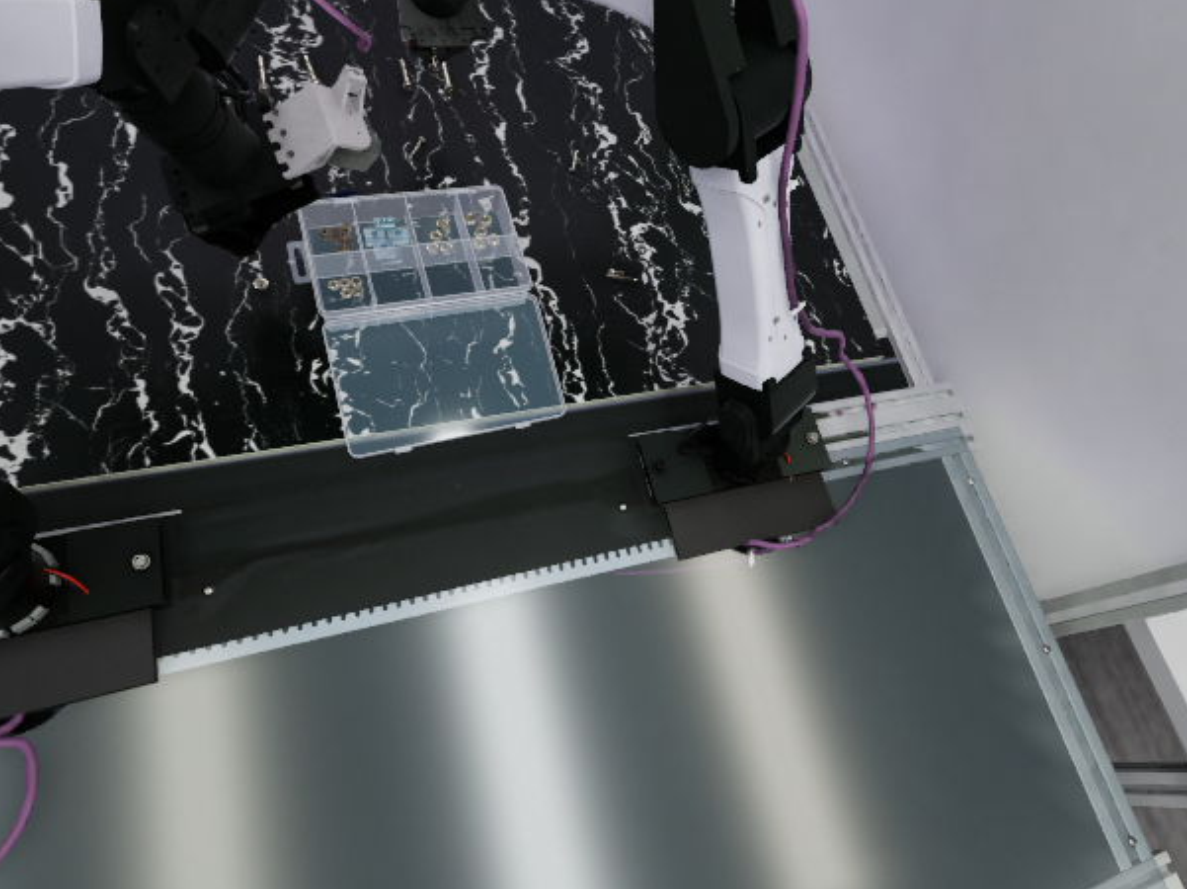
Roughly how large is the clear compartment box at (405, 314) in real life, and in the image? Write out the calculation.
Real span ≈ 21.1 cm
Endpoints: (323, 337), (531, 281)
Apparent span = √((531 − 323)² + (337 − 281)²) = 215 px
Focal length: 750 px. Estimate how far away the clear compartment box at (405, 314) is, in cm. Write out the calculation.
Depth = focal length × real span / apparent span = 750 × 21.1 / 215 = 73.6 cm
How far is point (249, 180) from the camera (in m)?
0.570
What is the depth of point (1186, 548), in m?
0.686
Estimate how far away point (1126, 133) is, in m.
0.682
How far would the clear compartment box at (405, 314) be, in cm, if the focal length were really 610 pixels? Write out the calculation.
Depth = focal length × real span / apparent span = 610 × 21.1 / 215 = 59.9 cm
